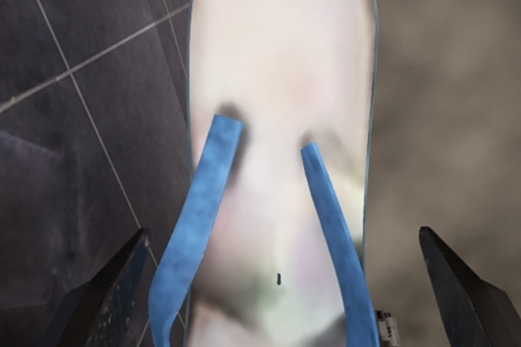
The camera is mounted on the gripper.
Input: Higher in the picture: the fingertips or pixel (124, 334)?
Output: The fingertips.
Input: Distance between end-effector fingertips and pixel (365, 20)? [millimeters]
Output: 79 mm.
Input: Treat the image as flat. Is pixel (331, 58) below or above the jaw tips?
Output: Above.
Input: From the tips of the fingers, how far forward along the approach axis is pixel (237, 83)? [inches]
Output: 1 in.
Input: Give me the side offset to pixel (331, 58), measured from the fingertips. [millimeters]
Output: 18 mm to the right.
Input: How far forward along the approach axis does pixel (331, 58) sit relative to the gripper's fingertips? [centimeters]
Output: 3 cm.
